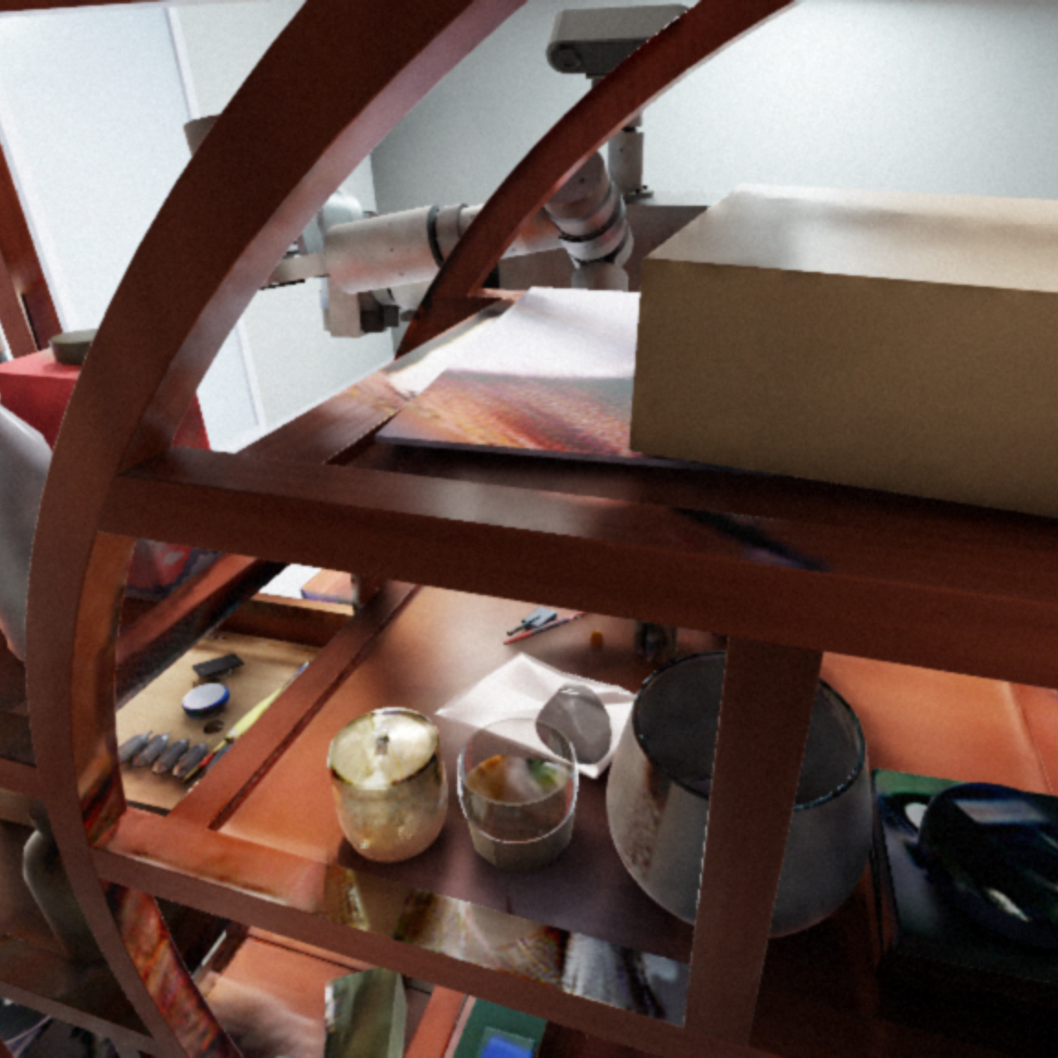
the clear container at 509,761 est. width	6.2 centimetres
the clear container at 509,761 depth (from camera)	44.3 centimetres
